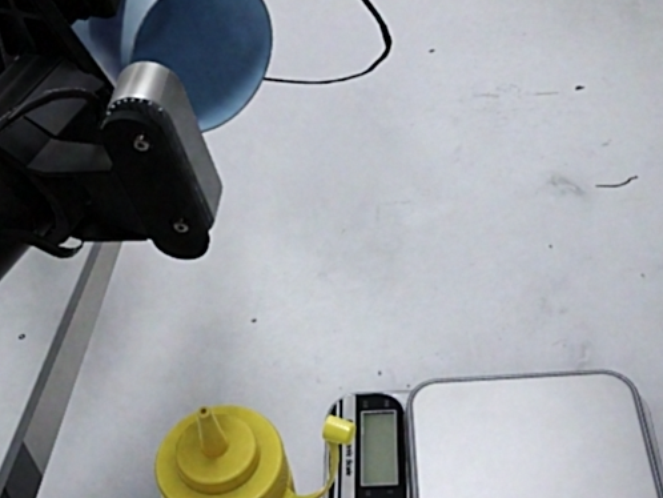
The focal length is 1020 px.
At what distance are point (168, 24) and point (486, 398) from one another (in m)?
0.30

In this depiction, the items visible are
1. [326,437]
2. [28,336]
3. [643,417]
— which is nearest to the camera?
[326,437]

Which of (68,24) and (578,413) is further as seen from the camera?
(578,413)

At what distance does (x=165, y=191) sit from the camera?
1.288ft

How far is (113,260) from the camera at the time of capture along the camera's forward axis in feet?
6.09

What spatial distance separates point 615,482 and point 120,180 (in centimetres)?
35.1

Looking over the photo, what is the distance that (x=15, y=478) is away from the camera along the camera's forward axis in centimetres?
102.6

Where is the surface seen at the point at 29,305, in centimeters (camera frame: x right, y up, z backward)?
(-23.1, -4.3, -77.7)

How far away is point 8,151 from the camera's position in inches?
15.59

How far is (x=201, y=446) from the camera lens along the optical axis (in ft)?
1.52

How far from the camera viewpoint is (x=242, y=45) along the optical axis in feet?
1.60

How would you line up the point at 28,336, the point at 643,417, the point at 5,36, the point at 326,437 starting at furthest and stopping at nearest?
the point at 28,336
the point at 643,417
the point at 5,36
the point at 326,437

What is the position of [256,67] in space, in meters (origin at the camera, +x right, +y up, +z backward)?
(-0.036, 0.086, -0.484)

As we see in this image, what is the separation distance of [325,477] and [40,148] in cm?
30.5

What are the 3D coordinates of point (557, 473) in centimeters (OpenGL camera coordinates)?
(13.2, -13.1, -59.2)

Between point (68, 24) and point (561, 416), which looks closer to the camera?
point (68, 24)

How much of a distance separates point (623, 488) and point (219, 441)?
0.26 m

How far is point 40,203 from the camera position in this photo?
1.354 feet

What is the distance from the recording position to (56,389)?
5.442ft

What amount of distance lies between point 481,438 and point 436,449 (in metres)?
0.03

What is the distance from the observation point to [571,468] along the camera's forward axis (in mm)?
593

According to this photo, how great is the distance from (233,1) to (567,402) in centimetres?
31.9

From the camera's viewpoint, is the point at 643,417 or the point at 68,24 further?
the point at 643,417
